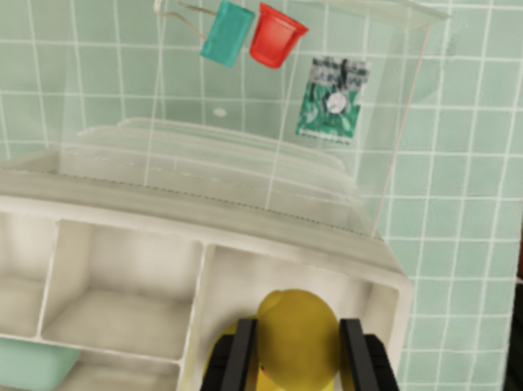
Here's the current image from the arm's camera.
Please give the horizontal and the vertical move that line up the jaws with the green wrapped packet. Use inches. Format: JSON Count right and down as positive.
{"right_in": 0.9, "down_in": -3.1}
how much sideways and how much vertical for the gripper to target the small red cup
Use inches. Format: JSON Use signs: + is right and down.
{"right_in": -0.5, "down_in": -4.6}
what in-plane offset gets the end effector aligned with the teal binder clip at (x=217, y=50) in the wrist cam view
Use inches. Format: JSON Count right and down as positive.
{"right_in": -1.8, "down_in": -4.3}
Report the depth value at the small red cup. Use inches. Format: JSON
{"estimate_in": 7.5}
